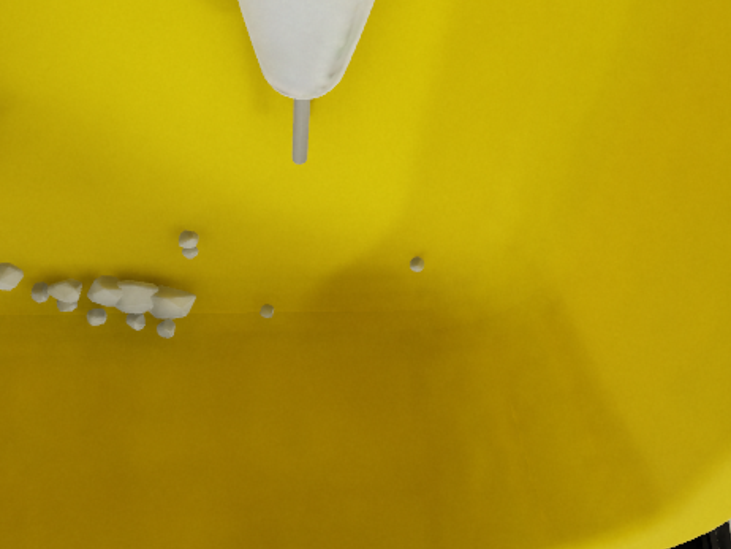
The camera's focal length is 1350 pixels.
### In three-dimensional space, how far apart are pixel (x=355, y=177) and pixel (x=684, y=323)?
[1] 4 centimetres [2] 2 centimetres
[1]

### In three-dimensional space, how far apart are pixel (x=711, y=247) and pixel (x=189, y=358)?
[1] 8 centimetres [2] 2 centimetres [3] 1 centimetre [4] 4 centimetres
[1]

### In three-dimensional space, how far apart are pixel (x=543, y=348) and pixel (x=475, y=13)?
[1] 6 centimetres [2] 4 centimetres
[1]

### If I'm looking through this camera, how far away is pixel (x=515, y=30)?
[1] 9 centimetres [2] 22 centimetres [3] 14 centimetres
[3]

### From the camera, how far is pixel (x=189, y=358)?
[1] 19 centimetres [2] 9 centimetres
[1]

